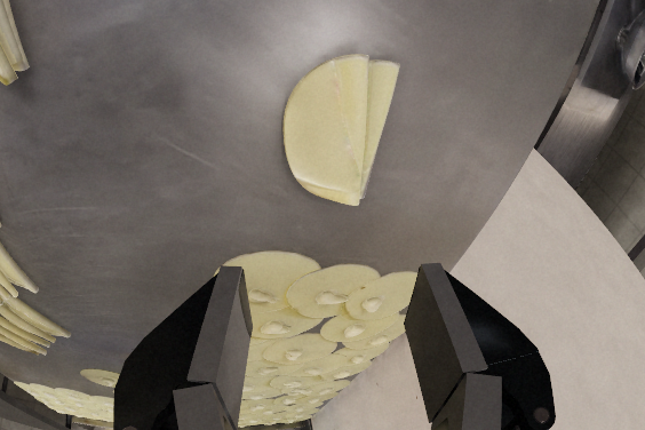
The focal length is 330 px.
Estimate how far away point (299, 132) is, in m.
0.161
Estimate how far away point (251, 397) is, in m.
0.457
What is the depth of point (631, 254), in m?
0.850
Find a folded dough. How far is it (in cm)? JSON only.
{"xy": [331, 135], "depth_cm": 15.8}
